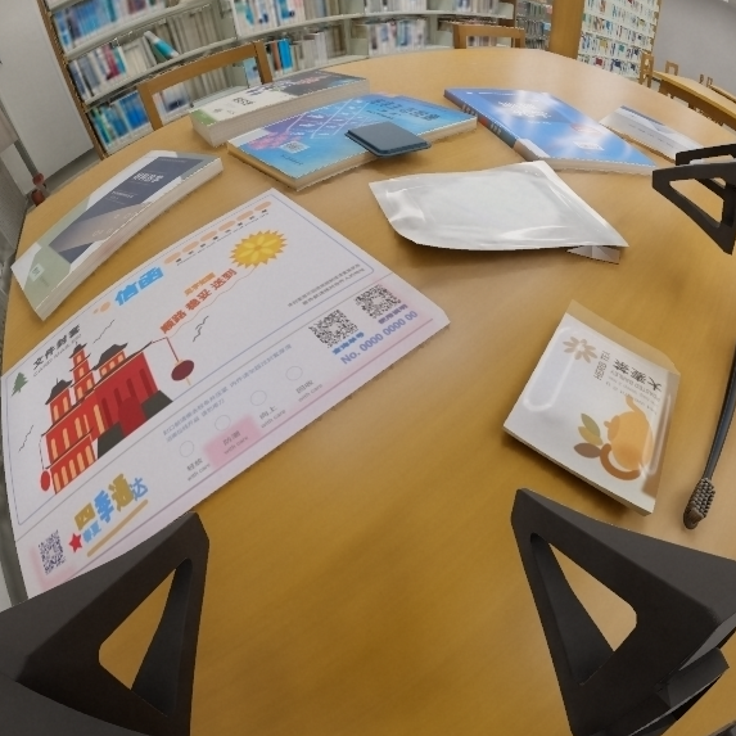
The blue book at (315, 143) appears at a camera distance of 35.8 centimeters.
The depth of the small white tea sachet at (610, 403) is 16.6 centimeters.
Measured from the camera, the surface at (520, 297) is 22.7 centimeters away.
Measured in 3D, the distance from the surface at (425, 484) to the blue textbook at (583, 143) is 45.5 centimeters.
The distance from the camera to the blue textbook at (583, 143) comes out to 35.2 centimeters.
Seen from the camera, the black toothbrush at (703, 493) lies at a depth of 12.9 centimeters.
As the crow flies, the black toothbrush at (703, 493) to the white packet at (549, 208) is 24.5 centimeters.
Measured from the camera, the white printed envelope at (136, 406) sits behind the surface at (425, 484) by 3.5 centimeters.
